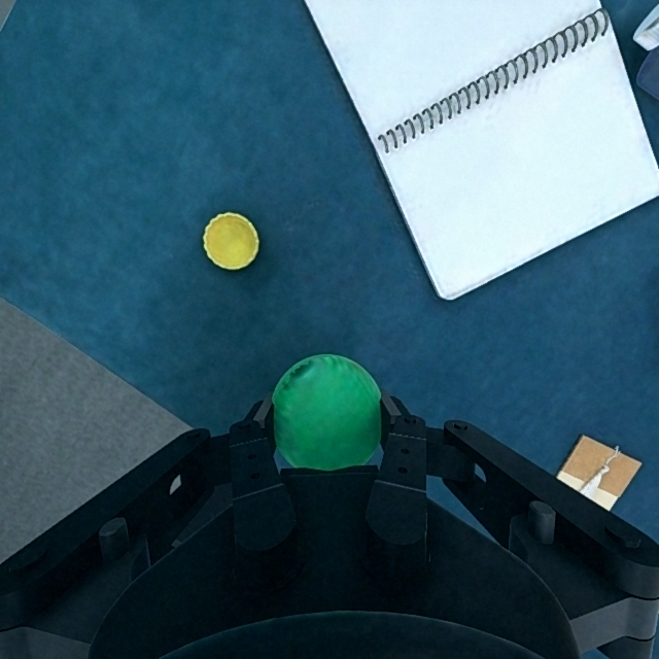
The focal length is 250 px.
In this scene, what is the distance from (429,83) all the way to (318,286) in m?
0.197

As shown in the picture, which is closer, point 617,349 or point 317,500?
point 317,500

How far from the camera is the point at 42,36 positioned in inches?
8.69

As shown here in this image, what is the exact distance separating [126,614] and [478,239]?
284mm

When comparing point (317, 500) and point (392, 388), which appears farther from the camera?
point (392, 388)

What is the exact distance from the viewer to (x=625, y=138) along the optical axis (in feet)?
0.712

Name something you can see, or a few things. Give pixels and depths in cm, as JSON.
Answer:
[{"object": "green ball", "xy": [345, 402], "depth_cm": 11.5}, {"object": "yellow round shell", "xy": [231, 230], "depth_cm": 23.3}]

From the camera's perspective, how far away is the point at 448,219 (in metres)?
0.228

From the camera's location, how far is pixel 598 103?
21.4 cm

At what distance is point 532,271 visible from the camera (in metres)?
0.240

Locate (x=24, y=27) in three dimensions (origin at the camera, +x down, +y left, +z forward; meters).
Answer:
(-0.263, 0.266, 0.220)

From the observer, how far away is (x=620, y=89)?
0.212m

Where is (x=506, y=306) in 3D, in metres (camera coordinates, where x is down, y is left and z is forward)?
(-0.022, -0.170, 0.244)

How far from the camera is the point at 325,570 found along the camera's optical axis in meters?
0.050

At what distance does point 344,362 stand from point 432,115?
236 millimetres

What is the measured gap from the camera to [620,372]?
0.823 feet

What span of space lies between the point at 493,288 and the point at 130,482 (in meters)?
0.286

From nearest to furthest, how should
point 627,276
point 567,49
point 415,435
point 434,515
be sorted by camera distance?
point 434,515 < point 415,435 < point 567,49 < point 627,276
